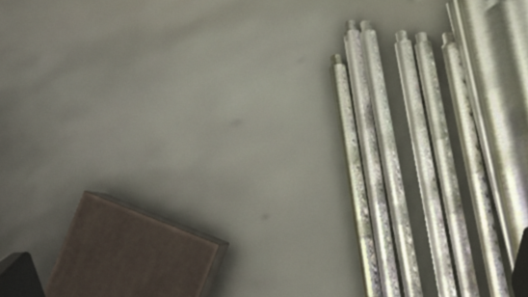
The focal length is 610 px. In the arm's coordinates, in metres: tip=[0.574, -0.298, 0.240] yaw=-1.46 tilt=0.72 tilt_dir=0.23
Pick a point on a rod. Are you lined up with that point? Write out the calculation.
Rod: pixel (434, 94)
Going straight down, the gripper lands at: (318, 239)
Gap right in the picture ≈ 0.058 m
Gap up in the picture ≈ 0.065 m
Picture right, in the arm's axes = (cos(yaw), sin(yaw)) = (cos(-1.46), sin(-1.46)) = (0.111, -0.994)
Picture up, in the arm's axes = (-sin(yaw), cos(yaw)) = (0.994, 0.111)
Move = gap right × picture right + gap up × picture up = 0.058 × (0.111, -0.994) + 0.065 × (0.994, 0.111) = (0.071, -0.050) m
Goal = tip + move = (0.574, -0.298) + (0.071, -0.050) = (0.645, -0.348) m
Distance to move = √(0.071² + (-0.050)²) = 0.087 m
Lined up (within 0.02 m)? 0.087 ≥ 0.02, so no
